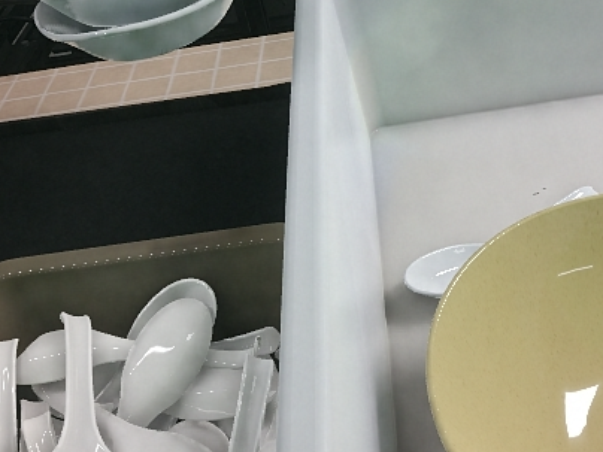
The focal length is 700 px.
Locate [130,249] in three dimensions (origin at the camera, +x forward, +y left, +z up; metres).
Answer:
(0.407, 0.099, -0.014)

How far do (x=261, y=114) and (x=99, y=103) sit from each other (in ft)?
0.616

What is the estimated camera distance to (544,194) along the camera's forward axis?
49.5cm

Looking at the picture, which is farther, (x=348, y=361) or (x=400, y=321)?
(x=400, y=321)

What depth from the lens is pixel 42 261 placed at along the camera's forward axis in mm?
414

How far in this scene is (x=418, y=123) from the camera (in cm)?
58.4

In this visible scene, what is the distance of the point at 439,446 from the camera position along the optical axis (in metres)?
0.372

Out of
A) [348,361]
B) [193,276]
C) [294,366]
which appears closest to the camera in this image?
[294,366]

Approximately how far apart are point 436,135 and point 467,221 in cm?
10.5

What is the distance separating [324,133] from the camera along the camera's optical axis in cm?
35.8

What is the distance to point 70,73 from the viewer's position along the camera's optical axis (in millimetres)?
778

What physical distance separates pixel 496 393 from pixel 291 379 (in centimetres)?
13.6

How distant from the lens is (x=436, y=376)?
0.310 m

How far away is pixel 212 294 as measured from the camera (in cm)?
39.9

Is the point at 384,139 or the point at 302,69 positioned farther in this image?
the point at 384,139

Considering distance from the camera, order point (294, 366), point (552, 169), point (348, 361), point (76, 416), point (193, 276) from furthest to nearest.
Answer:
1. point (552, 169)
2. point (193, 276)
3. point (76, 416)
4. point (348, 361)
5. point (294, 366)

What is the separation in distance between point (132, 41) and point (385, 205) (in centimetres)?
22.5

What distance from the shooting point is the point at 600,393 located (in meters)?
0.360

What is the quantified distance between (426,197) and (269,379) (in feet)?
0.735

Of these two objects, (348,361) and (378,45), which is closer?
(348,361)

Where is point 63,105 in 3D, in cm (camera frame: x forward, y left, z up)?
(73.1, 24.5, 12.4)

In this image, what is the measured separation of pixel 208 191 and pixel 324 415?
14.15 inches

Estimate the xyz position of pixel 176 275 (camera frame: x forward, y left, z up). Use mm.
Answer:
(406, 72, -29)
